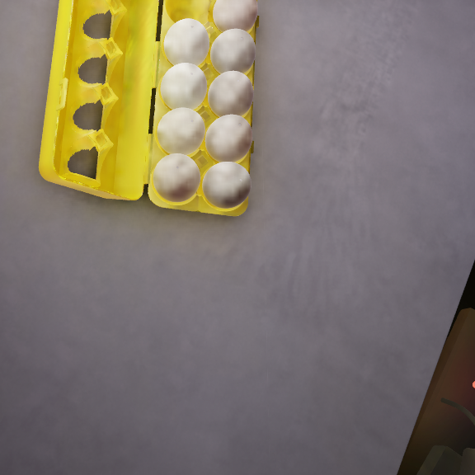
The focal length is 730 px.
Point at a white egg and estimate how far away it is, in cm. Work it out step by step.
Location: (225, 49)
Edge pixels: (210, 51), (255, 51)
Apparent size = 255 - 210 = 45 px
Actual size ≈ 4.2 cm
Distance = focal length · actual size / apparent size = 730 · 4.2 / 45 = 68.1 cm
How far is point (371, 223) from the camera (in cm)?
72.0
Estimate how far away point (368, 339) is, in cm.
69.2
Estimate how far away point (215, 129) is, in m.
0.643
